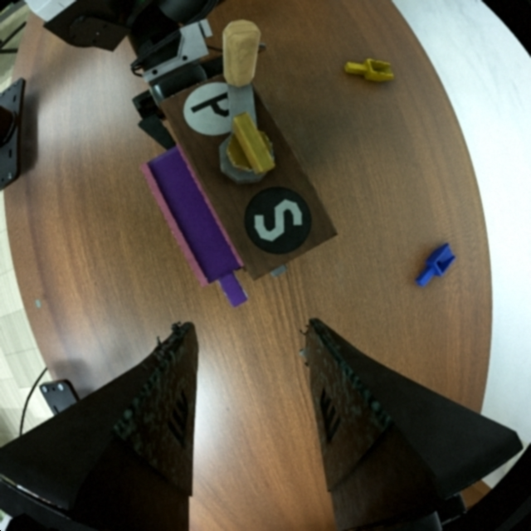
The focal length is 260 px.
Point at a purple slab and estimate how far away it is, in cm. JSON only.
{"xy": [184, 194], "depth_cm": 19.4}
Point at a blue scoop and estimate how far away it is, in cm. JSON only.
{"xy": [440, 263], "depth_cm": 34.6}
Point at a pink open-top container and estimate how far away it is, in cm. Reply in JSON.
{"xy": [161, 202], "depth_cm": 18.9}
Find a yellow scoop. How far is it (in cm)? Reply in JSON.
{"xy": [381, 70], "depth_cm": 30.4}
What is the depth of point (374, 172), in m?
0.32
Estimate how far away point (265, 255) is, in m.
0.14
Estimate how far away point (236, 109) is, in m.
0.12
